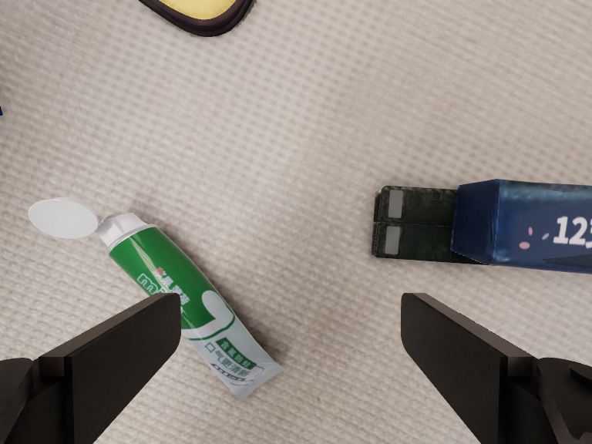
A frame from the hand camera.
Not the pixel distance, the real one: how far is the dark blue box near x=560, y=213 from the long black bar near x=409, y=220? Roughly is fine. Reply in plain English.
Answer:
9 cm
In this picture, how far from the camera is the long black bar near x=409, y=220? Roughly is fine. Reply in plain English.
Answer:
Looks like 17 cm.
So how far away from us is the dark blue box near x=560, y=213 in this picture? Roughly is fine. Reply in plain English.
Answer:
Approximately 13 cm.
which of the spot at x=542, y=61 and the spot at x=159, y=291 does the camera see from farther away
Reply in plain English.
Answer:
The spot at x=542, y=61 is further.
